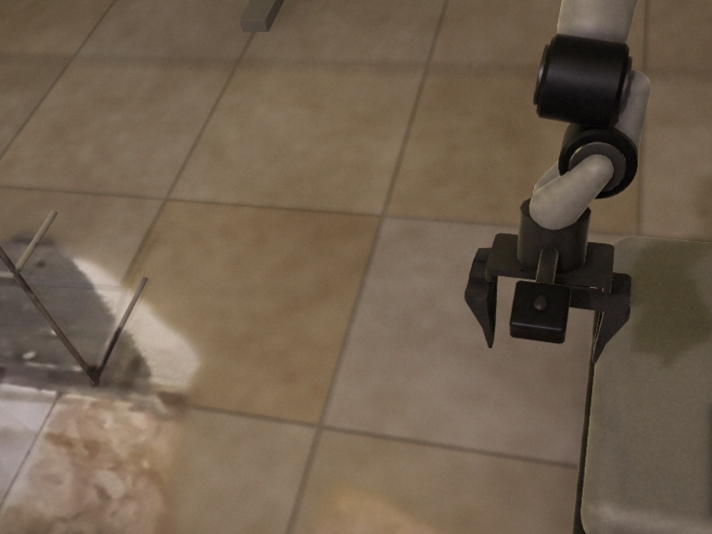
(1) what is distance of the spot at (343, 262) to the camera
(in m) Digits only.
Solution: 1.50
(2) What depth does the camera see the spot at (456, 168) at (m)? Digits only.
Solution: 1.62
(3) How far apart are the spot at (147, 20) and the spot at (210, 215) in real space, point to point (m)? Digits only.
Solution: 0.79
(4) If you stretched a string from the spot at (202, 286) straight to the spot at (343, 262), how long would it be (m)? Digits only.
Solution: 0.26
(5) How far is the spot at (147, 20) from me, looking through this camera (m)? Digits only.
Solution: 2.15
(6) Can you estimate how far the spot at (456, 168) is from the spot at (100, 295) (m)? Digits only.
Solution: 0.73
